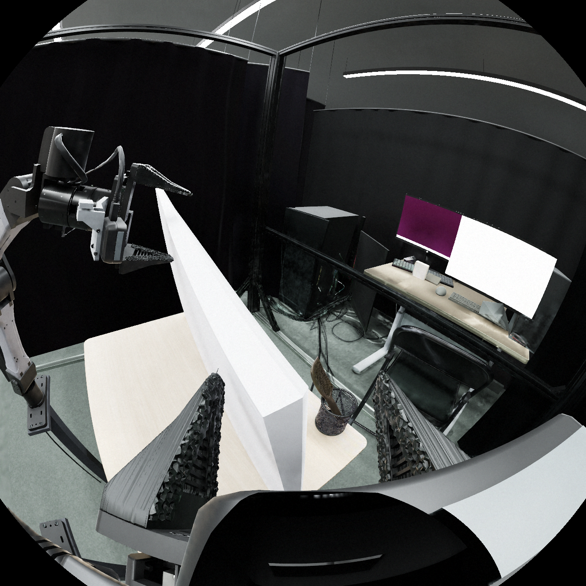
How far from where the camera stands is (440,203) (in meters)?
1.573

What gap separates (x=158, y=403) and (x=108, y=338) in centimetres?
37.5

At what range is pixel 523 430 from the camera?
67.4 centimetres

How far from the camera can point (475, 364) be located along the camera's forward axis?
0.653m

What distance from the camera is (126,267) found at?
26.3cm

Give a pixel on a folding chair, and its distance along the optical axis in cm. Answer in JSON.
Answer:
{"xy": [426, 361], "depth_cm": 85.6}

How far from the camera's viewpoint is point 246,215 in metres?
1.890

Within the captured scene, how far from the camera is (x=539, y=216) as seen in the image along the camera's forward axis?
102.0cm

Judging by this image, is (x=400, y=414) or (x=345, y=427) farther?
(x=345, y=427)

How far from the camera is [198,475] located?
0.081 metres

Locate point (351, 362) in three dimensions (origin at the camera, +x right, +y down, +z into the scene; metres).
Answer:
(0.420, 0.502, 1.693)

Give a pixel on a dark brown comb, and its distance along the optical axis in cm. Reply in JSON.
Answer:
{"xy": [319, 382], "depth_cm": 52.7}

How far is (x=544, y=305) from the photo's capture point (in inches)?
26.57

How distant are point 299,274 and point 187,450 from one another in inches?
74.51

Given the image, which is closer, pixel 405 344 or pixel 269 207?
pixel 405 344

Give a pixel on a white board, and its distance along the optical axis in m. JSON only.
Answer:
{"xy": [257, 407], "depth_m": 0.076}

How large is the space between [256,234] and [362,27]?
1.500m

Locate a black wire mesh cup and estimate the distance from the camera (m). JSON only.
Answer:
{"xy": [329, 430], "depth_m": 0.537}

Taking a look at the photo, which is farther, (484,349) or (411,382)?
(411,382)

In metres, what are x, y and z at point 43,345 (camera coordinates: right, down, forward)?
(-1.674, 0.352, 1.021)

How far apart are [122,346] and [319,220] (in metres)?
1.413
